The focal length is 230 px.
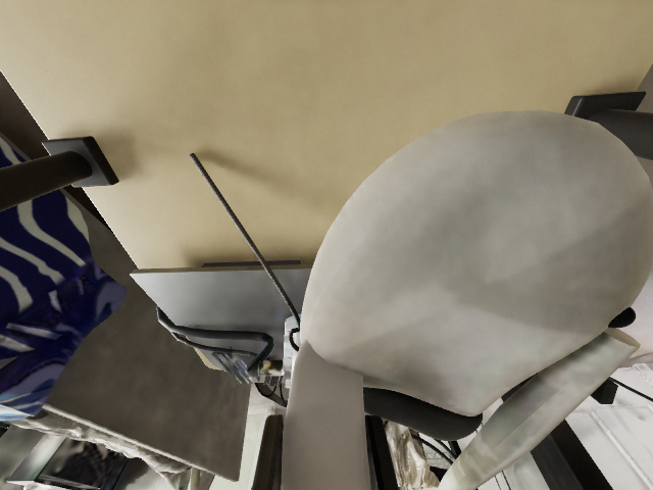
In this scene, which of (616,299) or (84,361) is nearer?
(616,299)

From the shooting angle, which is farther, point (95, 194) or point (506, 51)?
point (95, 194)

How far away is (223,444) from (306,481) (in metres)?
1.591

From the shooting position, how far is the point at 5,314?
0.631 meters

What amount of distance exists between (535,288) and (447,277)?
0.022 metres

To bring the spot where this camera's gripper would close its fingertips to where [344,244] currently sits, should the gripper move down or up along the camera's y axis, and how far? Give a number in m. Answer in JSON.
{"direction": "up", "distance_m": 0.076}

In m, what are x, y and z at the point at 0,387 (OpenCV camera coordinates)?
(-0.894, 0.388, 0.588)

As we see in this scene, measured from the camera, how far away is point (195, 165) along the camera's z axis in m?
0.296

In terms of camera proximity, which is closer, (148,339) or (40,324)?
(40,324)

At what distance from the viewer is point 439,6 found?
0.213m

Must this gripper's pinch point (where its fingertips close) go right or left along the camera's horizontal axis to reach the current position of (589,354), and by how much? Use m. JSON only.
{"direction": "right", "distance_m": 0.091}

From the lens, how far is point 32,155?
1002 mm

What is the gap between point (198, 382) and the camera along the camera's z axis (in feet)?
3.983

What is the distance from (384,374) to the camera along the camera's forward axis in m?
0.092

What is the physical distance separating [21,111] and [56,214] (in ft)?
1.740

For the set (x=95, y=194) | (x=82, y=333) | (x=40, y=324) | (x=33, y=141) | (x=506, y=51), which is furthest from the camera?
(x=33, y=141)

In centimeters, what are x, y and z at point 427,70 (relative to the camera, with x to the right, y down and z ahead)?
(10.2, -17.9, 24.0)

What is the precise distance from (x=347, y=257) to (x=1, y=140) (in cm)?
132.9

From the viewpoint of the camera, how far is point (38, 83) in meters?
0.243

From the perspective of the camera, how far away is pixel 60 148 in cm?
27.0

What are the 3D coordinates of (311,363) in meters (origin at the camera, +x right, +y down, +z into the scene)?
(-0.007, 0.050, 0.096)

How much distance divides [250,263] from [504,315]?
0.365 m

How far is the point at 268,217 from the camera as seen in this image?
13.40 inches

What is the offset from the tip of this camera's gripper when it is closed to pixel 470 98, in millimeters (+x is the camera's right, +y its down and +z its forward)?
(156, -234, 160)

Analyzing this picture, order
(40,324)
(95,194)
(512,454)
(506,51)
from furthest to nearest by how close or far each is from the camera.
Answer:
(40,324) → (95,194) → (506,51) → (512,454)

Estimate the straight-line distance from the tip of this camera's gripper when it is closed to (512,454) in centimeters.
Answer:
8.4

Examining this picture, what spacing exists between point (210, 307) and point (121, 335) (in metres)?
0.898
